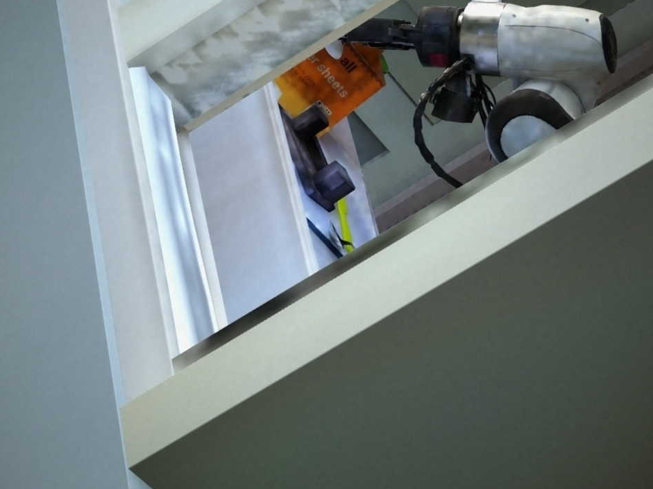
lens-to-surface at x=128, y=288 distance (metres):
1.8
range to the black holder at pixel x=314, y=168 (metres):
2.9
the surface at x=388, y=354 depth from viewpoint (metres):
1.6
